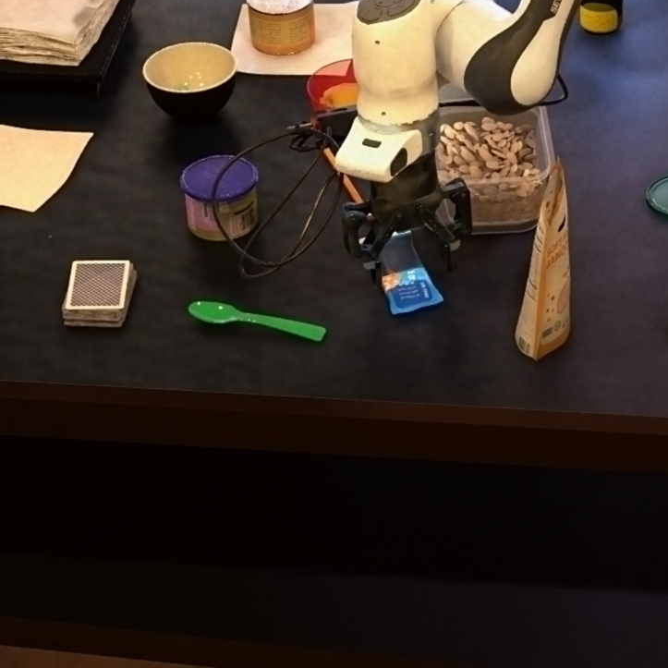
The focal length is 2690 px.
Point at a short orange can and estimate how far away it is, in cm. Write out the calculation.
Pixel: (267, 27)
Edge pixels: (249, 19), (314, 15)
Size in pixels = sqrt((314 - 249)^2 + (19 - 15)^2) = 65 px
Actual size: about 8.3 cm
Depth = focal length * actual size / size in pixels = 2690 * 8.3 / 65 = 343.5 cm
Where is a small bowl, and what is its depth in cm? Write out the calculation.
Pixel: (212, 83)
Edge pixels: (145, 83), (235, 83)
Size in pixels = 235 - 145 = 90 px
Actual size: about 10.8 cm
Depth = focal length * actual size / size in pixels = 2690 * 10.8 / 90 = 322.8 cm
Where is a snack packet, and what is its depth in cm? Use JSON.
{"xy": [540, 319], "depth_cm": 283.2}
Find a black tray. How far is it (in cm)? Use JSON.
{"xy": [30, 78], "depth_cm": 331.7}
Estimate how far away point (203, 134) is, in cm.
325.8
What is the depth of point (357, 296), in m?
2.976
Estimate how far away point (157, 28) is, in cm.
347.0
